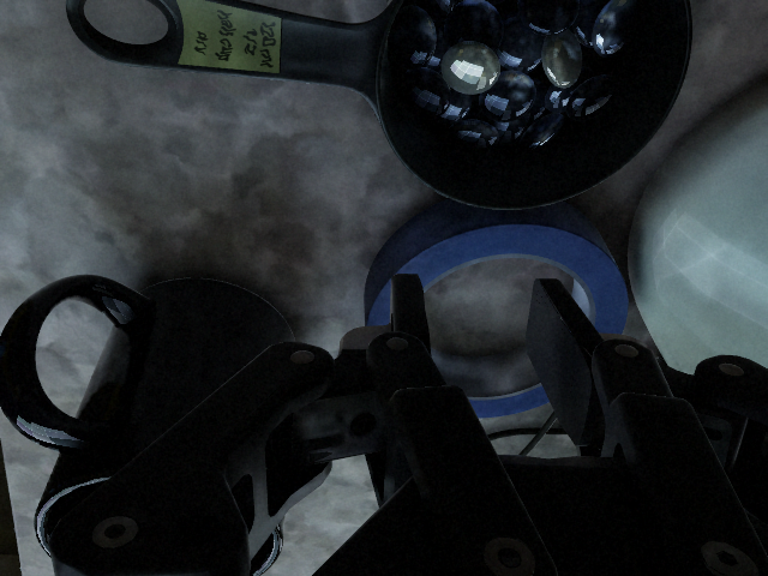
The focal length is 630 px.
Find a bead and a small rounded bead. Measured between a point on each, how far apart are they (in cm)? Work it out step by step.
Bead: at (430, 95), depth ≈ 19.3 cm
Small rounded bead: at (481, 67), depth ≈ 18.4 cm
Difference in the image plane ≈ 1.5 cm
Depth difference = 19.3 − 18.4 = 0.9 cm
Straight-line distance = √(difference in the image plane² + depth difference²) = √(1.5² + 0.9²) = 1.7 cm
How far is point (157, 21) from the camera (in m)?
0.196
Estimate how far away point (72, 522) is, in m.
0.078
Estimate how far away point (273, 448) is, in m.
0.123
